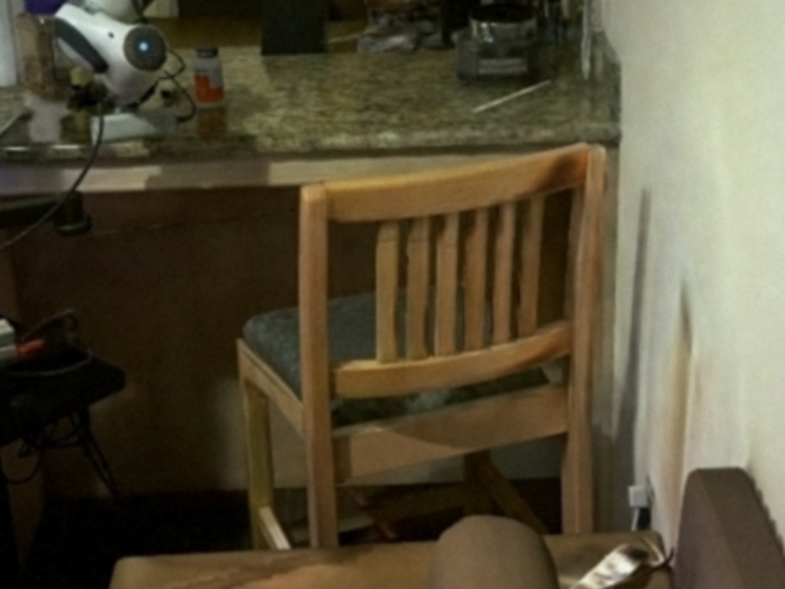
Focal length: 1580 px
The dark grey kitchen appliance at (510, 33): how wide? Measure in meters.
0.17 metres
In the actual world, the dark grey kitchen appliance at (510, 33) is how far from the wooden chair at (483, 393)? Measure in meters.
0.70 metres
